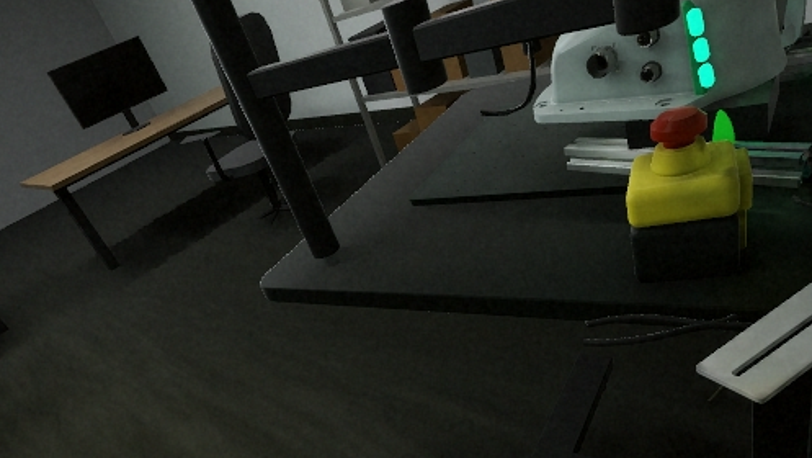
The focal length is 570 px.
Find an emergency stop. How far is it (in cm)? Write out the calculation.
Location: (701, 229)
Opposite edges: (682, 106), (697, 277)
Size in pixels = sqrt((697 - 682)**2 + (277 - 106)**2) = 172 px
Physical size ~ 11.6 cm
Distance from the camera = focal length * physical size / size in pixels = 570 * 11.6 / 172 = 38.4 cm
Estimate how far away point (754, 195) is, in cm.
46.3
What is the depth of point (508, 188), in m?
0.605
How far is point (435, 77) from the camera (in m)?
0.407
